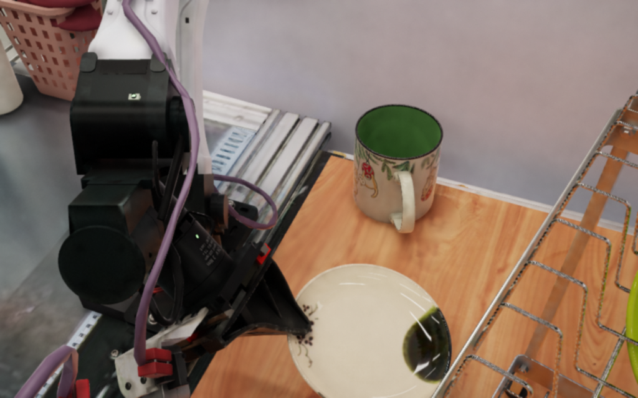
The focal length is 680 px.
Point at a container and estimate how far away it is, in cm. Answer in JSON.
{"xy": [396, 131], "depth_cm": 85.5}
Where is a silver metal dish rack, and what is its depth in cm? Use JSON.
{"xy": [527, 367], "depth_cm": 62.3}
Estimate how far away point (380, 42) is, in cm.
86.0
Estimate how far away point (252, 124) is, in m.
0.969
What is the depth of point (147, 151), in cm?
49.1
